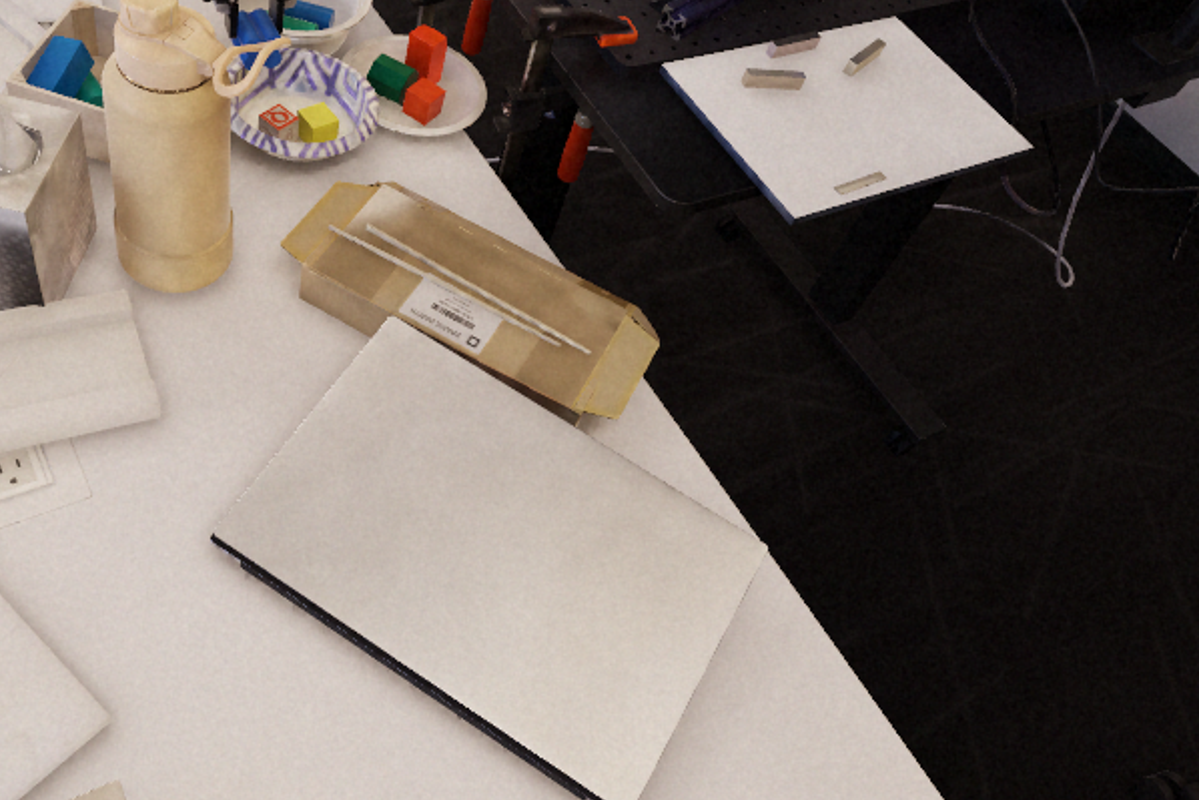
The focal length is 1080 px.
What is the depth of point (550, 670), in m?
0.74
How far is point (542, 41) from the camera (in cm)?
94.5
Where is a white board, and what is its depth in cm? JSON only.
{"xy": [817, 119], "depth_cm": 96.3}
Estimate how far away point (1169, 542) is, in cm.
194.7
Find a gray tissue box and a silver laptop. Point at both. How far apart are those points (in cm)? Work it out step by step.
Gray tissue box: at (11, 189), depth ~ 76.8 cm
Silver laptop: at (367, 520), depth ~ 78.0 cm
Difference across the image ~ 34.6 cm
Depth difference = 78.0 - 76.8 = 1.2 cm
Total distance = sqrt(difference across the image**2 + depth difference**2) = sqrt(34.6**2 + 1.2**2) = 34.6 cm
